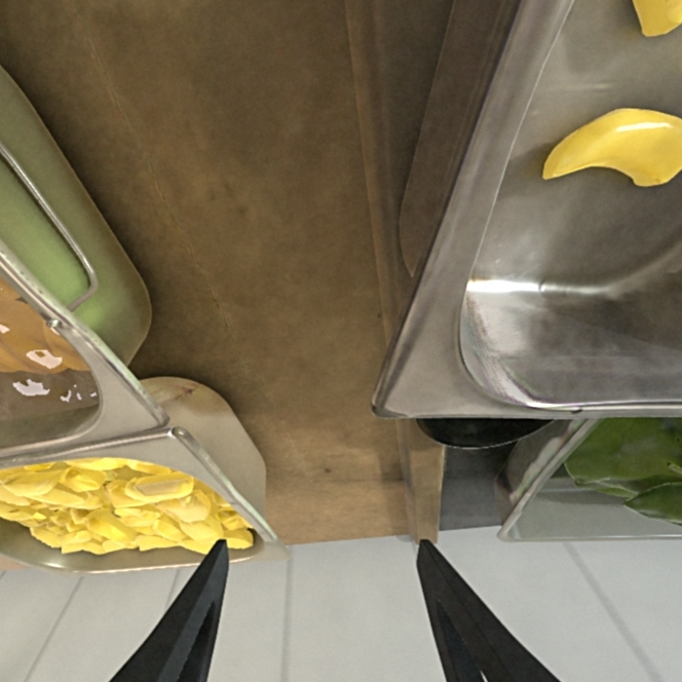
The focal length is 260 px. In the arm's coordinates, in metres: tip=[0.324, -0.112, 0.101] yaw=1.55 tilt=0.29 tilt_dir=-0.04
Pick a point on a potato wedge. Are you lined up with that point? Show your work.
Potato wedge: at (152, 486)
Going straight down, the gripper lands at: (315, 314)
Gap right in the picture: about -0.138 m
Gap up in the picture: about -0.111 m
Picture right, in the arm's axes = (cos(yaw), sin(yaw)) = (cos(1.55), sin(1.55)) = (0.021, 1.000)
Picture up, in the arm's axes = (-sin(yaw), cos(yaw)) = (-1.000, 0.021)
Move = gap right * picture right + gap up * picture up = -0.138 * (0.021, 1.000) + (-0.111) * (-1.000, 0.021) = (0.108, -0.140) m
New position = tip + move = (0.324, -0.112) + (0.108, -0.140) = (0.432, -0.252) m
Distance to move = sqrt(0.108^2 + (-0.140)^2) = 0.177 m
Lined up (within 0.02 m)? 0.177 >= 0.02, so no
